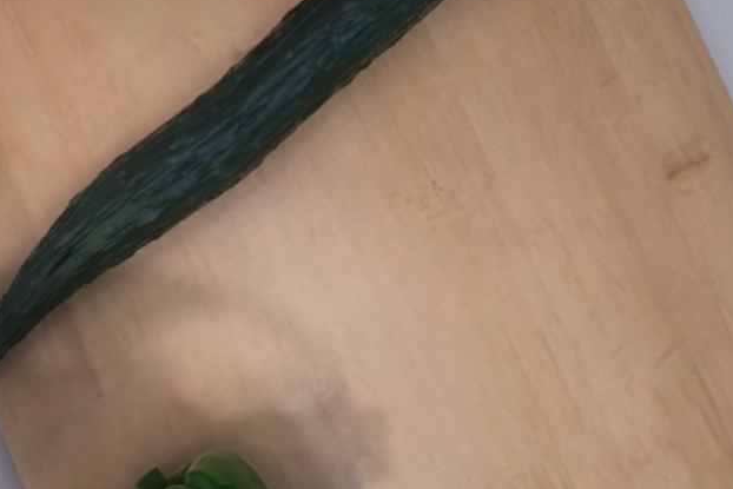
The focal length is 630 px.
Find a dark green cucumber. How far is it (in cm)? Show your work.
Pixel: (199, 133)
Edges: (225, 73), (284, 141)
Apparent size = sqrt((284 - 225)^2 + (141 - 73)^2) = 90 px
Real size ≈ 3.5 cm
Depth = focal length * real size / apparent size = 630 * 3.5 / 90 = 24.5 cm
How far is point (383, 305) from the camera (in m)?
0.273
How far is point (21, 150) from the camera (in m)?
0.270
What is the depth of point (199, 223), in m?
0.271
